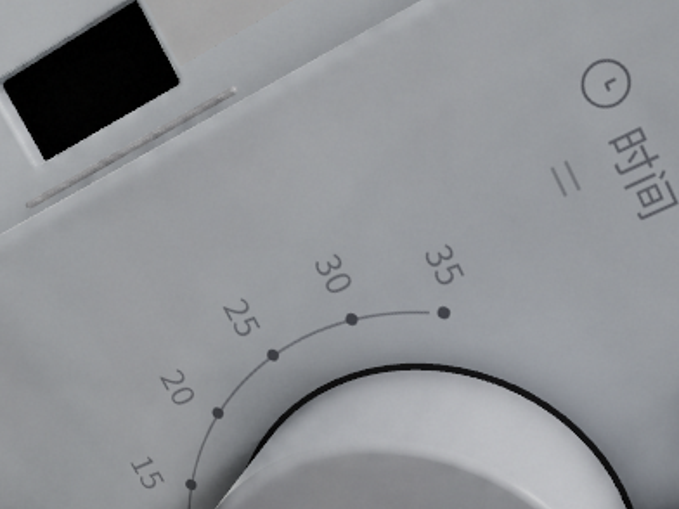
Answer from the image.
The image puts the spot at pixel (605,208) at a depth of 9 cm.
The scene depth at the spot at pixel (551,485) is 8 cm.
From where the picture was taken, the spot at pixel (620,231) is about 9 cm away.
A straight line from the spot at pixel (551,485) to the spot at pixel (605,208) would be 2 cm long.
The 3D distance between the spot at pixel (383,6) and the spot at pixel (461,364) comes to 5 cm.
